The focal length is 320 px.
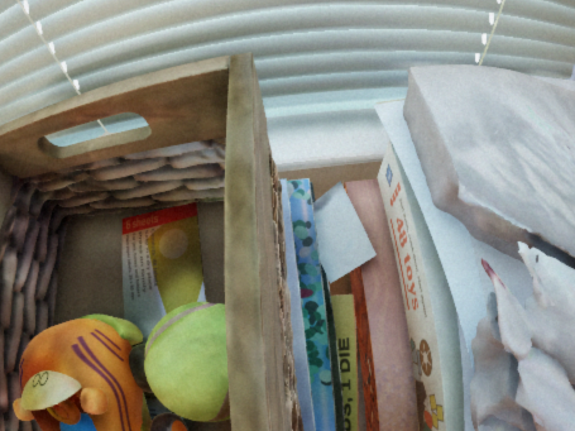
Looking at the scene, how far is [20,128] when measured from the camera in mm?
126

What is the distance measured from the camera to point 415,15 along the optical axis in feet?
0.548

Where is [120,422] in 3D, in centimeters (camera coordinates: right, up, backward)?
(-8.3, -10.8, -12.3)

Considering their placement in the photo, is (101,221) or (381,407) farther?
(101,221)

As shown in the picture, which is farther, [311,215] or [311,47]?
[311,215]

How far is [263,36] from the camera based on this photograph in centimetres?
17.6

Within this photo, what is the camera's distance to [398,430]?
0.543 ft

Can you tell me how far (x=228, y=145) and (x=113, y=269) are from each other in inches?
6.36

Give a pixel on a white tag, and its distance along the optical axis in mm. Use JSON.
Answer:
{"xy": [351, 249], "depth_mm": 214}

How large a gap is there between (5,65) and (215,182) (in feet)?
0.652

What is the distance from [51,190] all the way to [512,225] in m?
0.275

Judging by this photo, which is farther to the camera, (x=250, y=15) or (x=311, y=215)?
(x=311, y=215)

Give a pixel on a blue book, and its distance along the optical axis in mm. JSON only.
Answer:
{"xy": [325, 396], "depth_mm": 172}

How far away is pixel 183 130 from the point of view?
151 mm

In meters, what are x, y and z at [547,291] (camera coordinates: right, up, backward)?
(0.102, -0.031, -0.093)

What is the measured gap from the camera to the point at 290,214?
0.720ft

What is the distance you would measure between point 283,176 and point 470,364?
235mm

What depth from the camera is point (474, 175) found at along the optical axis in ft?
0.405

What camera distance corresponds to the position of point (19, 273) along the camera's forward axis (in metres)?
0.162
